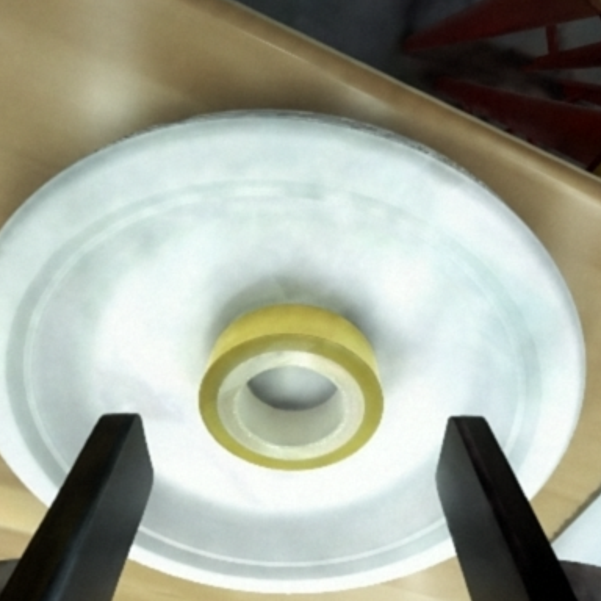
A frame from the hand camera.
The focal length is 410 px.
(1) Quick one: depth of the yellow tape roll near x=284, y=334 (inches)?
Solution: 3.7 in.
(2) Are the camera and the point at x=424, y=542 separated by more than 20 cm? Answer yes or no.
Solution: No.
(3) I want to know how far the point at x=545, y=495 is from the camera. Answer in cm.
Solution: 16.0 cm.
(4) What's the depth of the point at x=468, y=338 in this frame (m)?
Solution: 0.109 m.
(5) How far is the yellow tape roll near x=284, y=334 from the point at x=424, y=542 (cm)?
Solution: 8.9 cm.
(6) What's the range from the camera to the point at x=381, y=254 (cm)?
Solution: 9.7 cm.
